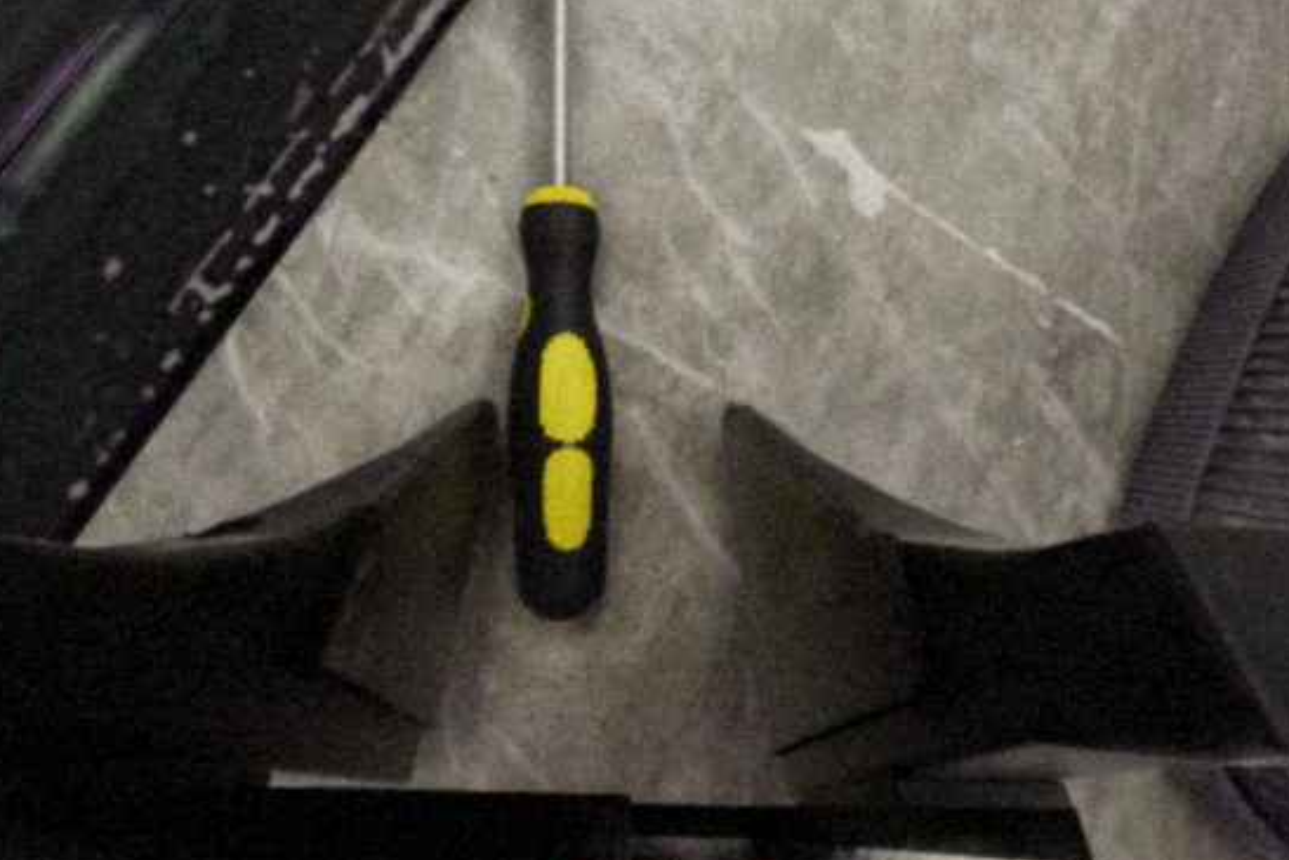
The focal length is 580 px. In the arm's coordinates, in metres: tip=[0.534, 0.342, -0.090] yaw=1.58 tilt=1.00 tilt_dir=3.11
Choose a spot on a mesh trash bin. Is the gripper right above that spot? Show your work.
Mesh trash bin: at (1184, 399)
Going straight down, the gripper lands at: (609, 395)
Error right in the picture ≈ 0.162 m
Error up in the picture ≈ 0.003 m
Picture right, in the arm's axes = (cos(yaw), sin(yaw)) = (cos(1.58), sin(1.58)) = (-0.009, 1.000)
Picture up, in the arm's axes = (-sin(yaw), cos(yaw)) = (-1.000, -0.009)
Move = error right × picture right + error up × picture up = 0.162 × (-0.009, 1.000) + 0.003 × (-1.000, -0.009) = (-0.004, 0.162) m
New position = tip + move = (0.534, 0.342) + (-0.004, 0.162) = (0.530, 0.504) m
Length of the move = √((-0.004)² + 0.162²) = 0.162 m
Lined up (within 0.02 m)? 0.162 ≥ 0.02, so no
